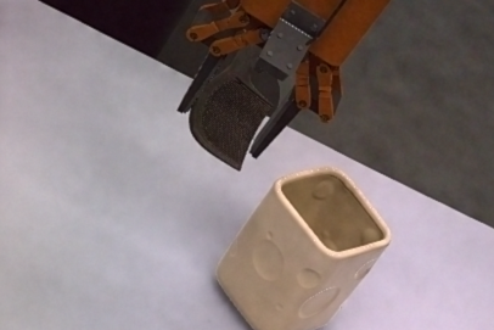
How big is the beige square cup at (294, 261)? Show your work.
True size ~ 13.5 cm
Endpoints: (248, 323), (354, 184)
Size in the image = sqrt((354 - 248)**2 + (323 - 184)**2) = 175 px
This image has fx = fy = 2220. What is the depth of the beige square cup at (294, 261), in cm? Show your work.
Depth = focal length * true size / size in the image = 2220 * 13.5 / 175 = 171.3 cm
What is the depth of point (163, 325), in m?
1.667
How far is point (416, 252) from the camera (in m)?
1.882
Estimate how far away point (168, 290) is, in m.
1.696
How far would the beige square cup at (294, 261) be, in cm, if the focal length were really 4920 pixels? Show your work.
Depth = focal length * true size / size in the image = 4920 * 13.5 / 175 = 379.5 cm
